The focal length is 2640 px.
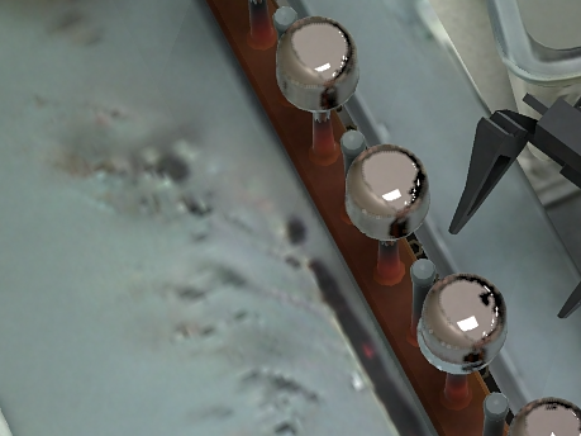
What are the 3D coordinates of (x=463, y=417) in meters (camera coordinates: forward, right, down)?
(1.816, 0.119, 0.137)

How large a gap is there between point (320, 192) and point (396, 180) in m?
0.205

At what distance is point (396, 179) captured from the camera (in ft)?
5.512

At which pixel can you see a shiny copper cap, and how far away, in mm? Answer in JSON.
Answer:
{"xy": [457, 320], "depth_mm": 1646}

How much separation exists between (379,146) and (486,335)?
144 millimetres

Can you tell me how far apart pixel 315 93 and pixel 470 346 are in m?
0.201

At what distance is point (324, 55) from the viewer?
171.2 cm

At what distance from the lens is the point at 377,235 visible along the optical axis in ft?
5.605

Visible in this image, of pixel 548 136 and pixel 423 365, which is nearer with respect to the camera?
pixel 548 136

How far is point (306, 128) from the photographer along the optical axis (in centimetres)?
189.5

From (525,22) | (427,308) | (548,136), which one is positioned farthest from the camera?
(525,22)

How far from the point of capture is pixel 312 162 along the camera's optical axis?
1887 mm

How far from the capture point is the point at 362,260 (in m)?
1.860

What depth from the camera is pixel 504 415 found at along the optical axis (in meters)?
1.680

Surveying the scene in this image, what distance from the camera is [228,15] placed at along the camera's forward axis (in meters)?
1.930

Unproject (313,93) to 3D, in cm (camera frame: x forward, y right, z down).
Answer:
(172.0, 1.5, -8.1)

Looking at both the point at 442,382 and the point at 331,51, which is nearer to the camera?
the point at 331,51

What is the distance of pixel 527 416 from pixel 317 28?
0.961 feet
